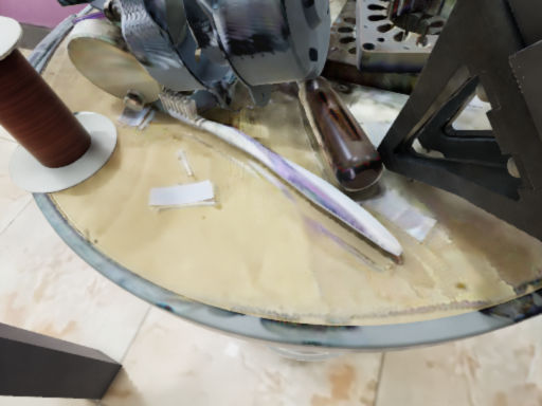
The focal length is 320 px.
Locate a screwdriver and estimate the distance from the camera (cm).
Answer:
(354, 164), 13.2 cm

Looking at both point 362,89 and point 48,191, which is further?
point 362,89

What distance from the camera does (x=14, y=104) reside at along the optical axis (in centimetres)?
13.8

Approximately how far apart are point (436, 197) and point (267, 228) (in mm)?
77

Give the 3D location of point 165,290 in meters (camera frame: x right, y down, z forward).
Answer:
(-0.043, 0.035, 0.131)

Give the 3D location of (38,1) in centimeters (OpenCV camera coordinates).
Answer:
(-66.8, -58.0, 92.8)

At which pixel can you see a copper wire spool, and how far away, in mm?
(58, 135), 158 mm

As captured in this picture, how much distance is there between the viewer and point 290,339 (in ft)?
0.385

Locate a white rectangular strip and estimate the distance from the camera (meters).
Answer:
[160,197], 0.155 meters

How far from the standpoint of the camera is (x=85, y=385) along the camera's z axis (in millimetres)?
478

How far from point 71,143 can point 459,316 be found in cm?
19.1

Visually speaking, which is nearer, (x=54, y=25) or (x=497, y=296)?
(x=497, y=296)

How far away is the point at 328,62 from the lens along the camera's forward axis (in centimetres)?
18.5

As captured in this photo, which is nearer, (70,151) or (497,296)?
(497,296)

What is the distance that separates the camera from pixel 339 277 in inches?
5.06

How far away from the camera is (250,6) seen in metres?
0.118

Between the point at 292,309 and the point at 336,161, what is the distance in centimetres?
6.4

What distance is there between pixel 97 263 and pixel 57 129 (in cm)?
7.0

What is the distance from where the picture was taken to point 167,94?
0.577ft

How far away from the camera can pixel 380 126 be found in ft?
0.554
